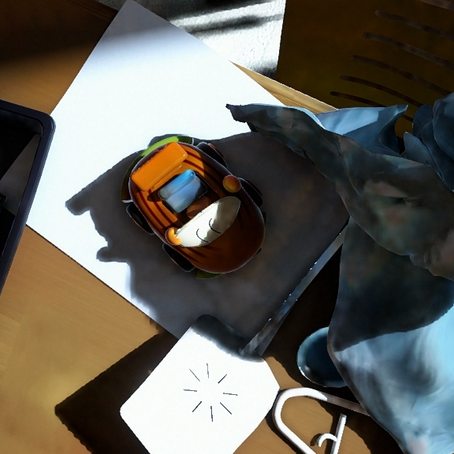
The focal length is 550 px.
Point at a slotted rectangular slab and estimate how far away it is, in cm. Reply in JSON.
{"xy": [162, 399], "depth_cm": 41.6}
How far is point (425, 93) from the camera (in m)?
0.665
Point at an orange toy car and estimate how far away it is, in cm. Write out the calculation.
Position in the image: (199, 203)
Opposite edges: (143, 151), (249, 259)
Apparent span = √((249 - 143)² + (259 - 151)²) = 151 px
Physical span ≈ 12.2 cm
Distance = focal length · physical span / apparent span = 550 · 12.2 / 151 = 44.4 cm
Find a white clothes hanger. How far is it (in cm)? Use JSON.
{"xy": [280, 399], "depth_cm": 45.3}
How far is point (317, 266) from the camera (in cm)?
45.4
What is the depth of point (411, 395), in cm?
41.3
